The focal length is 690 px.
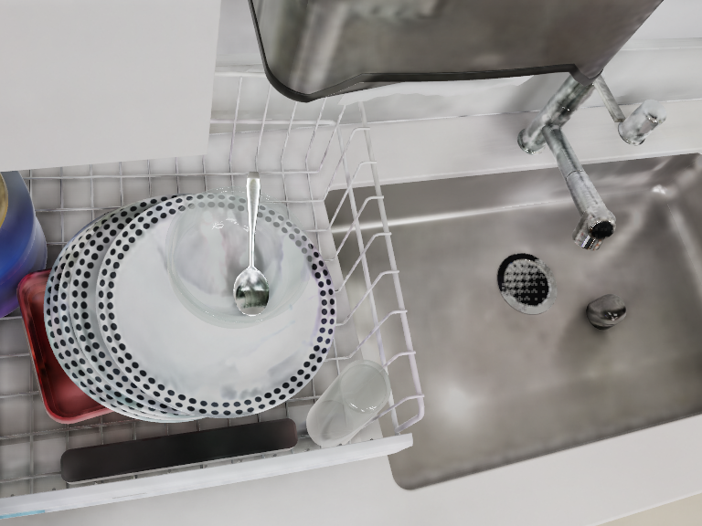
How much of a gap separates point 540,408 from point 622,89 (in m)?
0.54

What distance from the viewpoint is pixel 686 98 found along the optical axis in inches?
47.32

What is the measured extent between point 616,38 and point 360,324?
57.8cm

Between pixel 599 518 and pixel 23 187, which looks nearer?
pixel 23 187

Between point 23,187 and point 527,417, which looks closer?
point 23,187

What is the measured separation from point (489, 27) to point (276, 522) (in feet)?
1.89

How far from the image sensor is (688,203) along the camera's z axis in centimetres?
124.3

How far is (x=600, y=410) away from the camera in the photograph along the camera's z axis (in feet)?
3.58

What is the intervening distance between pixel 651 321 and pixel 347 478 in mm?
655

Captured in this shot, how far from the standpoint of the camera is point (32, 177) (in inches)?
34.20

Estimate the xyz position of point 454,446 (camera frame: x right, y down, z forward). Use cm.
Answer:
(15.4, 27.1, 101.4)

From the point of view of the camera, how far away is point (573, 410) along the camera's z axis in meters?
1.08

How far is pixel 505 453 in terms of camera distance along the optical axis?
102.6 centimetres

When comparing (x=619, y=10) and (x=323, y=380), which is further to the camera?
(x=323, y=380)

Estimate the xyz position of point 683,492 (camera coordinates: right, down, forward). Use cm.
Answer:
(45.1, 31.2, 91.8)

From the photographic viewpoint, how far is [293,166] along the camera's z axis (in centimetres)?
96.9

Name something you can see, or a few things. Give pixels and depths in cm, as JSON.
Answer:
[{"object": "dinner plate", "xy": [57, 325], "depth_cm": 72.5}, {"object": "drinking glass", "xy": [335, 408], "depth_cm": 70.4}, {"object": "long dark bar", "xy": [140, 457], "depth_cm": 74.6}, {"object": "white dish rack", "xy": [152, 486], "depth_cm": 65.0}]

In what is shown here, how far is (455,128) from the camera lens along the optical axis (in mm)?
1062
